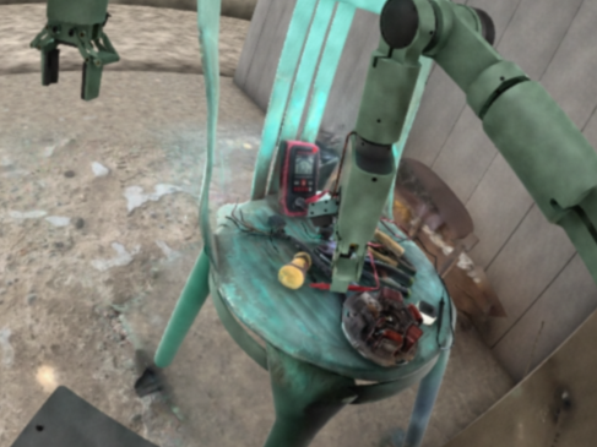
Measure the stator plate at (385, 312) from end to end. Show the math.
Physical size ≈ 11.9 cm
Edges: (353, 294), (414, 355)
Size in the image = √((414 − 353)² + (355 − 294)²) = 86 px
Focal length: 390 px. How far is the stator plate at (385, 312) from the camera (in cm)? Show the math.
Distance = focal length × physical size / size in the image = 390 × 11.9 / 86 = 54.0 cm
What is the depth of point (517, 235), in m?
1.144
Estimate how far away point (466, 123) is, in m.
1.217
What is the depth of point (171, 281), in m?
1.013
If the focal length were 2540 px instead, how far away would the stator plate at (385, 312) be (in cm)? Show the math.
Distance = focal length × physical size / size in the image = 2540 × 11.9 / 86 = 351.5 cm
